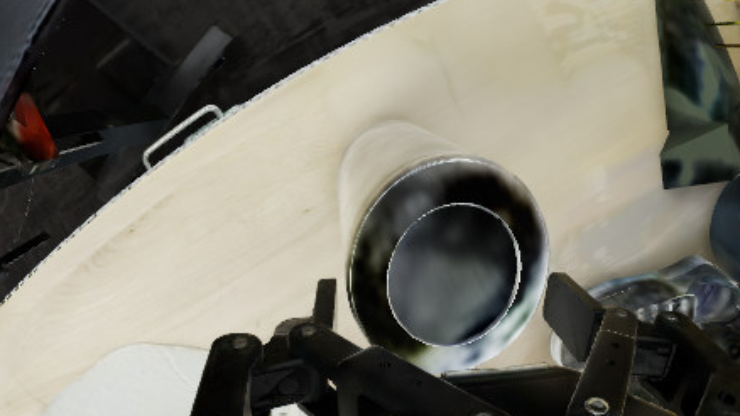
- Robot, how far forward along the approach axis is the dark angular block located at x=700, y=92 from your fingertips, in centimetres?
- 12.0 centimetres.
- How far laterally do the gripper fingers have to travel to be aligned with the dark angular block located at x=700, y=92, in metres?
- Right by 0.264 metres.
